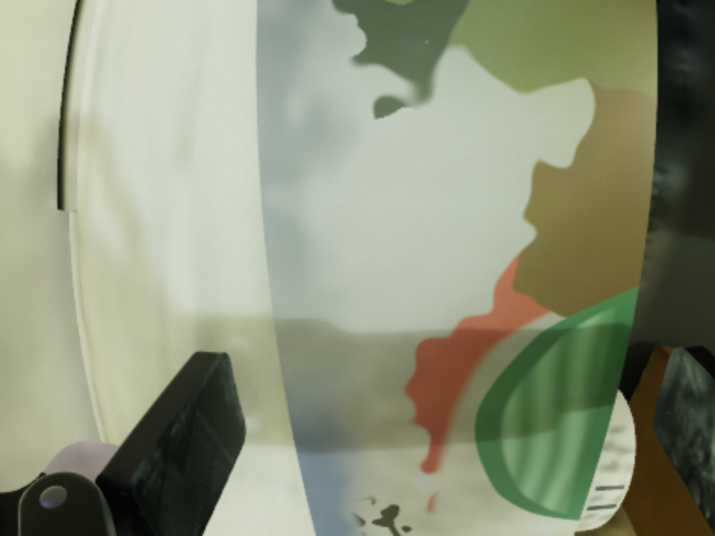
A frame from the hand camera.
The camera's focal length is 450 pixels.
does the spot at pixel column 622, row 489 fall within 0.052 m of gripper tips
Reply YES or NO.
NO.
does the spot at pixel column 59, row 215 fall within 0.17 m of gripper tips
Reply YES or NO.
YES.
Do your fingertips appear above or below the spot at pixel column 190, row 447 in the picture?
Above.
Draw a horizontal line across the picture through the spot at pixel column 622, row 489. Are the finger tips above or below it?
Above.
